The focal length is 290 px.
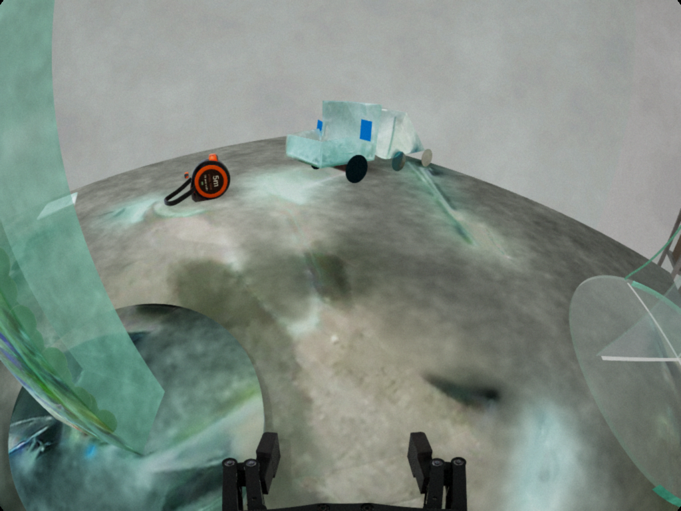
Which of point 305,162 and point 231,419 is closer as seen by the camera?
point 231,419

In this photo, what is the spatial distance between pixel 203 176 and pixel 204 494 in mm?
424

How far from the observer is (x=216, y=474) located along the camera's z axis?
109 mm

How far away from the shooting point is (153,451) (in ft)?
0.365

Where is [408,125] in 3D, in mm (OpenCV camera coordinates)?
(160, -305, 625)

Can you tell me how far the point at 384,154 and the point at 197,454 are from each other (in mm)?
594

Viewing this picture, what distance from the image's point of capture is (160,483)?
0.317ft

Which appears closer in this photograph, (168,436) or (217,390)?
(168,436)

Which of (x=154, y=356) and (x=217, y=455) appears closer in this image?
(x=217, y=455)

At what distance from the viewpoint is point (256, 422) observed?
0.139 metres

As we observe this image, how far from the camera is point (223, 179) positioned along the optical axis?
43.1 centimetres

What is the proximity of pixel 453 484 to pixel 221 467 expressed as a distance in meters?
0.111

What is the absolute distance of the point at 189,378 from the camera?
157mm

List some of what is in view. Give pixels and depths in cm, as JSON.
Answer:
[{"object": "model truck", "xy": [368, 122], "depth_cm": 47.3}]

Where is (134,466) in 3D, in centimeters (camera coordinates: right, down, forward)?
(-11.1, 11.4, 10.0)

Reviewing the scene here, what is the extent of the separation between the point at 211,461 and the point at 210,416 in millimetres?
28

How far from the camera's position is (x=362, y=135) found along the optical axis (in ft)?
1.609

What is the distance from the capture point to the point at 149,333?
0.605ft
